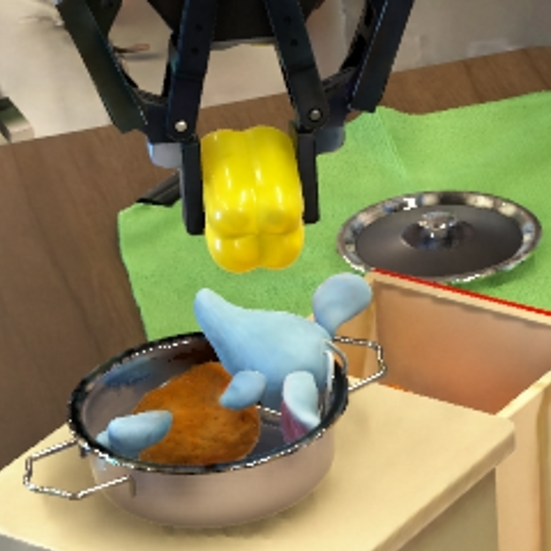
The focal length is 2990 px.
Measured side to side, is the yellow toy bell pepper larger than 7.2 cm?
no
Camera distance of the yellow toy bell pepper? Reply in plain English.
It's roughly 113.3 cm from the lens.
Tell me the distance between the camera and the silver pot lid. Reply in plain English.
I'd say 141.5 cm.
